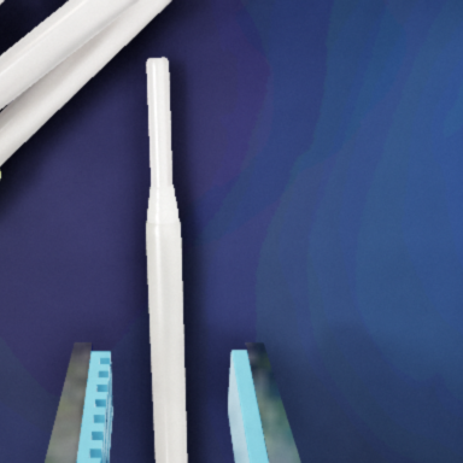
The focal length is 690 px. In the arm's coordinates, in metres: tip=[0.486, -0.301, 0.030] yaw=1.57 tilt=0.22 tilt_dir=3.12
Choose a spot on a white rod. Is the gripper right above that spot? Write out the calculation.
White rod: pixel (165, 394)
Going straight down, the gripper lands at: (166, 342)
Offset right in the image: about 0.000 m
Offset up in the image: about -0.014 m
Image right, in the arm's axes = (cos(yaw), sin(yaw)) = (cos(1.57), sin(1.57)) = (0.001, 1.000)
Image up, in the arm's axes = (-sin(yaw), cos(yaw)) = (-1.000, 0.001)
Move = offset right * image right + offset up * image up = 0.000 * (0.001, 1.000) + (-0.014) * (-1.000, 0.001) = (0.014, 0.000) m
New position = tip + move = (0.486, -0.301) + (0.014, 0.000) = (0.500, -0.301) m
Length of the move = sqrt(0.014^2 + 0.000^2) = 0.014 m
Lined up (within 0.02 m)? 0.014 < 0.02, so yes
